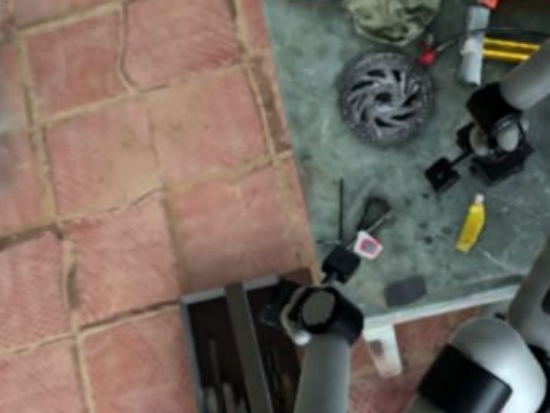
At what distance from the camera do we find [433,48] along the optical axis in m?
1.863

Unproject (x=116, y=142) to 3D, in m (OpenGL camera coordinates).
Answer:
(-0.381, 0.154, -2.698)

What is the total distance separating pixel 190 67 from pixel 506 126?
1.321 meters

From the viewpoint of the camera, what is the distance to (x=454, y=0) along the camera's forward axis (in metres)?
1.907

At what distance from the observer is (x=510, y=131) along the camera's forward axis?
1.534m

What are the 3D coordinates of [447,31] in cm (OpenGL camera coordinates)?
(29.7, 29.9, -189.3)

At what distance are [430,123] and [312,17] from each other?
285mm

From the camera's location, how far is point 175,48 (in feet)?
9.009

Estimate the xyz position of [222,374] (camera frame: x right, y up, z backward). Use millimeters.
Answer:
(-114, -366, -2467)

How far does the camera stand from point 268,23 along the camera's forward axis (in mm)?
1943

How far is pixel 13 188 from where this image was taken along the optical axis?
2.708 metres

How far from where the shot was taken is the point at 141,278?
258.8cm

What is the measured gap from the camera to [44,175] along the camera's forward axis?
2.705m

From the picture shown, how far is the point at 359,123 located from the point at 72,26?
1.200 meters

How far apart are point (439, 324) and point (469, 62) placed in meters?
0.779

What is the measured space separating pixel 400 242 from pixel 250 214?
842mm

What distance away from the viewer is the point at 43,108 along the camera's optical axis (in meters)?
2.759

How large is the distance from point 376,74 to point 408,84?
60 mm
